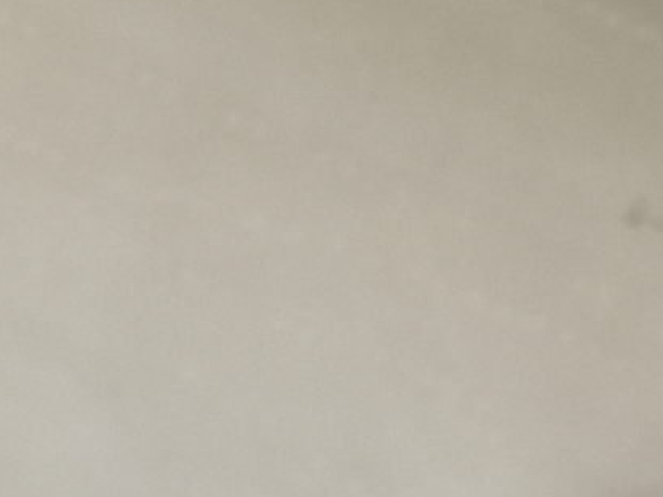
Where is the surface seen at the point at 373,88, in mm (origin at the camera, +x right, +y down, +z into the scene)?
(5, -19, 199)

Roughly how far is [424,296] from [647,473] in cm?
3.7

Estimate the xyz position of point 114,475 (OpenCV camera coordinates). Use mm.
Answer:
(-26, 27, 195)

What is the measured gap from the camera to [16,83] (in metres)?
0.188

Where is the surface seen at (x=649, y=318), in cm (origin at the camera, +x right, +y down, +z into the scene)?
(3.9, 0.9, 21.1)

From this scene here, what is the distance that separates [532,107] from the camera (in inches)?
8.07

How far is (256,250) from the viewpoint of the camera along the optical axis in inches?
7.77

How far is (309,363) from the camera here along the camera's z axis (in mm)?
200

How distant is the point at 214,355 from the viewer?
19.7 centimetres

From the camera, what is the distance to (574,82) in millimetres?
206

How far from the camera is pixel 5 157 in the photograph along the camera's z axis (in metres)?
0.189

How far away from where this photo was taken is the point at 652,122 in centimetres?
20.9

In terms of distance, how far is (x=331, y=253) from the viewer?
0.200 metres
